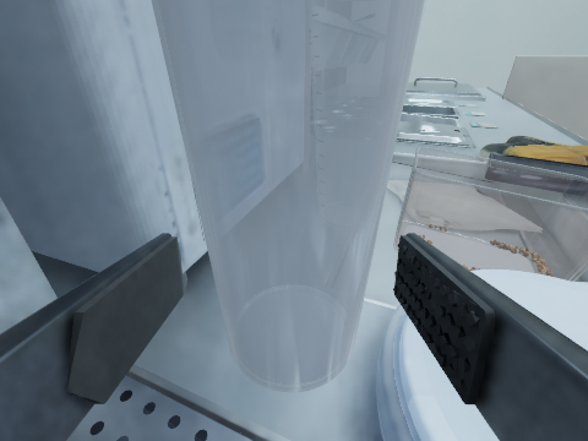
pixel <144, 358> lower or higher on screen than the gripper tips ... lower
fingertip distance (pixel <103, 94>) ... 9.9 cm
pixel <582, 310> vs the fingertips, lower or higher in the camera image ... lower
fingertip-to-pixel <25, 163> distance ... 15.0 cm
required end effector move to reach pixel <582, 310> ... right 13.9 cm / down 3.2 cm / forward 1.8 cm
